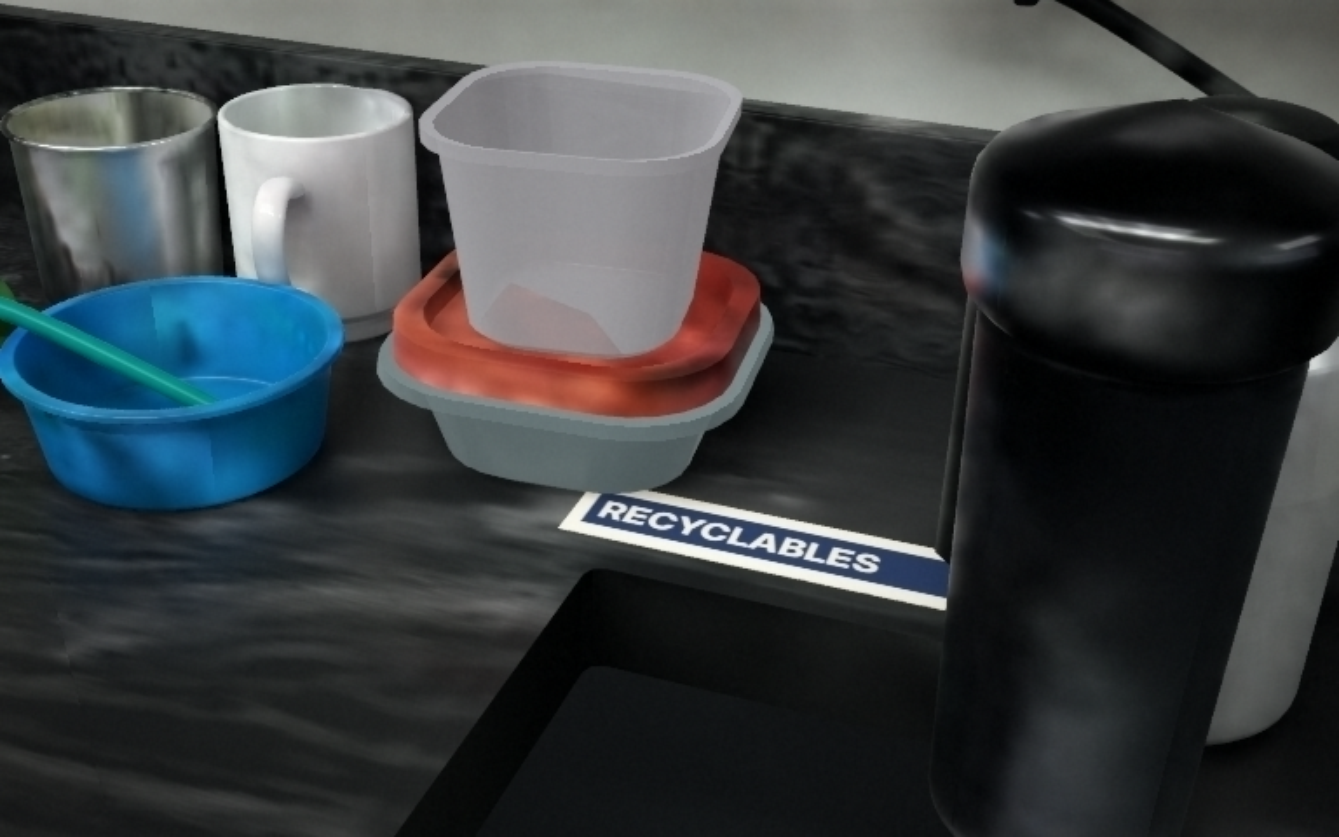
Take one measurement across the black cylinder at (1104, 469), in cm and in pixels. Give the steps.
Actual size ≈ 7.0 cm
Edges: (960, 460), (1277, 480)
Size in pixels = √((1277 − 960)² + (480 − 460)²) = 318 px
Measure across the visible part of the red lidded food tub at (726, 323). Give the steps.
Actual size ≈ 13.4 cm
Edges: (376, 370), (758, 373)
Size in pixels = √((758 − 376)² + (373 − 370)²) = 382 px
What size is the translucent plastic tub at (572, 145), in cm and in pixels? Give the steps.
Actual size ≈ 9.0 cm
Edges: (446, 198), (707, 220)
Size in pixels = √((707 − 446)² + (220 − 198)²) = 262 px
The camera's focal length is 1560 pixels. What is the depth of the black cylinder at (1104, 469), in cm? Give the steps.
Depth = focal length × actual size / size in pixels = 1560 × 7.0 / 318 = 34.3 cm
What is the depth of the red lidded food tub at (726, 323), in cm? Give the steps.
Depth = focal length × actual size / size in pixels = 1560 × 13.4 / 382 = 54.7 cm
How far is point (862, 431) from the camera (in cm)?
61.1
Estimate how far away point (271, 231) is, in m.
0.601
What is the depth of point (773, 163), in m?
0.634
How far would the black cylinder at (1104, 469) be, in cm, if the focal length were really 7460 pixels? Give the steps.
Depth = focal length × actual size / size in pixels = 7460 × 7.0 / 318 = 164.2 cm
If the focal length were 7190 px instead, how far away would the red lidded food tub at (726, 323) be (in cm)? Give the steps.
Depth = focal length × actual size / size in pixels = 7190 × 13.4 / 382 = 252.2 cm
